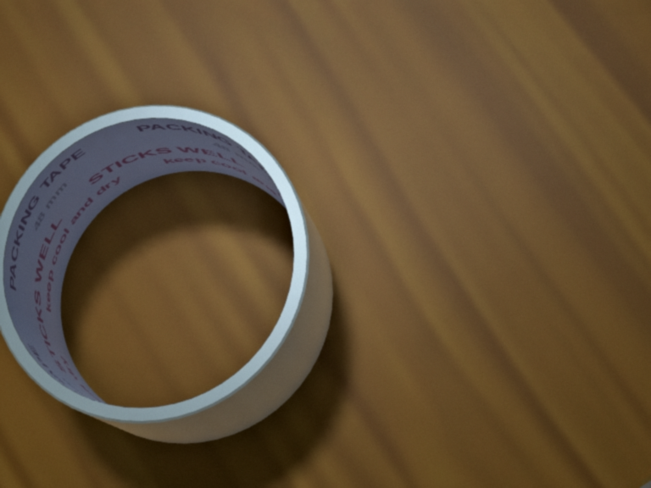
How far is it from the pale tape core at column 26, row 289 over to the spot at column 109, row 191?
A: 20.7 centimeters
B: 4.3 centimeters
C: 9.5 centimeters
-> B
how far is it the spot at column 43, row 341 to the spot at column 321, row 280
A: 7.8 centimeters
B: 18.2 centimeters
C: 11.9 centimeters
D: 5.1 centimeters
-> A
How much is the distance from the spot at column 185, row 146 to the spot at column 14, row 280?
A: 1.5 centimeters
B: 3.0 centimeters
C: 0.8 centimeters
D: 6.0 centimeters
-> D
